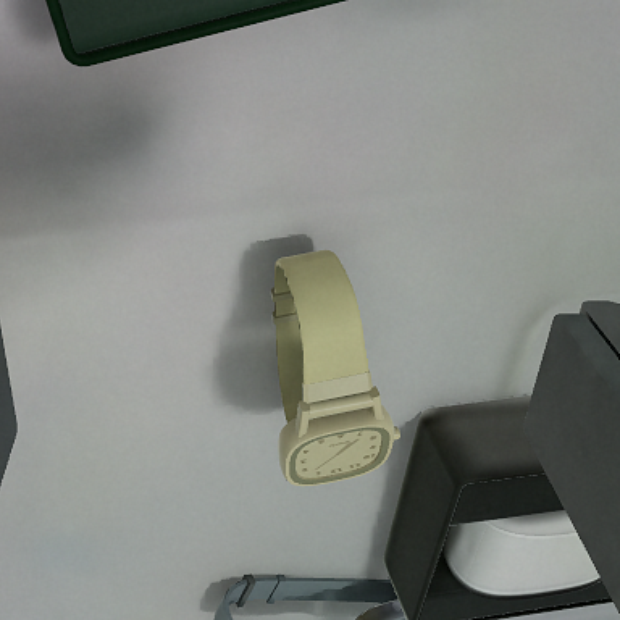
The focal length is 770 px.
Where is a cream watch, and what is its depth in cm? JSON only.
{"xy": [326, 360], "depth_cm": 21.2}
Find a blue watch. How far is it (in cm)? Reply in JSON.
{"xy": [377, 593], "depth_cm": 37.6}
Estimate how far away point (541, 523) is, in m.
0.29
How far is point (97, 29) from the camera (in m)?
0.15
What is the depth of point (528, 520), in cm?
29.3
